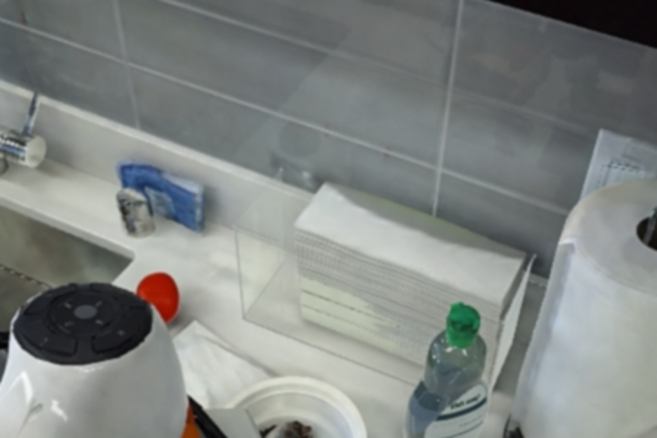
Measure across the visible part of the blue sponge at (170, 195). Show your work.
Real span ~ 13.1 cm
Edges: (116, 171), (204, 210)
Span in the image = sqrt((204 - 116)**2 + (210 - 171)**2) = 96 px
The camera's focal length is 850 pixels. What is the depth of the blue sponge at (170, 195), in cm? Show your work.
Depth = focal length * real span / span in the image = 850 * 13.1 / 96 = 116.0 cm
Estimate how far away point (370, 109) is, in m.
0.898
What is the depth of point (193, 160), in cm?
105.9
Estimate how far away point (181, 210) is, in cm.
109.3
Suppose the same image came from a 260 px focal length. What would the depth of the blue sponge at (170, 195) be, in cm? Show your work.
Depth = focal length * real span / span in the image = 260 * 13.1 / 96 = 35.5 cm
